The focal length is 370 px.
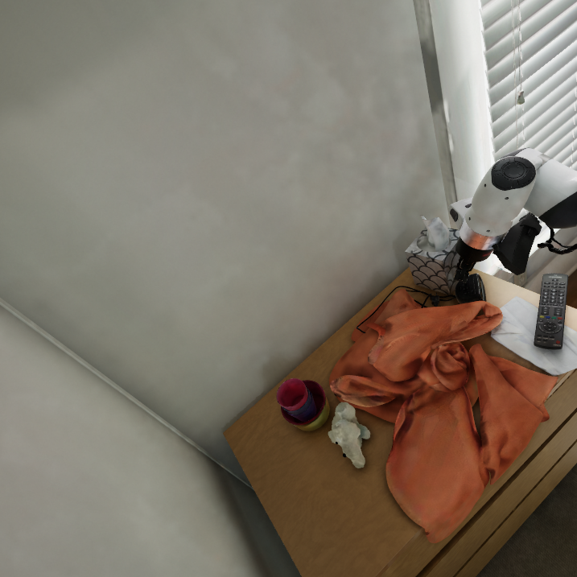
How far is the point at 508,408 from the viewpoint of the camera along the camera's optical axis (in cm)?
72.0

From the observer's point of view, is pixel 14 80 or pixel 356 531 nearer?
pixel 14 80

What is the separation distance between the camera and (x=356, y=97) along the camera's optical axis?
0.832 m

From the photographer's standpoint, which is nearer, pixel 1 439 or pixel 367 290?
pixel 1 439

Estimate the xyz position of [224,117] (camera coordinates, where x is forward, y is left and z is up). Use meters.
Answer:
(0.705, 0.121, 0.320)

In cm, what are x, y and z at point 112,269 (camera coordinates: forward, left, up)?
(71.1, 33.7, 3.5)

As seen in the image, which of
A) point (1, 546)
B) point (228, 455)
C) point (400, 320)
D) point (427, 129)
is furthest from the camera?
point (228, 455)

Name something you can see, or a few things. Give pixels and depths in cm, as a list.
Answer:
- orange cloth (432,434): 75.5 cm
- black remote control (546,320): 81.6 cm
- tissue (434,224): 89.0 cm
- dresser drawer (468,535): 87.9 cm

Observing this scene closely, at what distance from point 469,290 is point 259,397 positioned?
625 mm

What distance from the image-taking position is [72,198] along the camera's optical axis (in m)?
0.632

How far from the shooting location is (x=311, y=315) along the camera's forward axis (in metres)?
1.033

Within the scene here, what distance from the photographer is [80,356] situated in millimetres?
743

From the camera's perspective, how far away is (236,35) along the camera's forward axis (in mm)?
660

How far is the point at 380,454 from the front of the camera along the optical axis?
79.2cm

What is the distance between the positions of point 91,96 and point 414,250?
77.8cm

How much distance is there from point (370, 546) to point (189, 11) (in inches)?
38.69

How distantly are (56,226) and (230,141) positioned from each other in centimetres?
34.9

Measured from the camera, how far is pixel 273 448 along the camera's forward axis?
2.974 ft
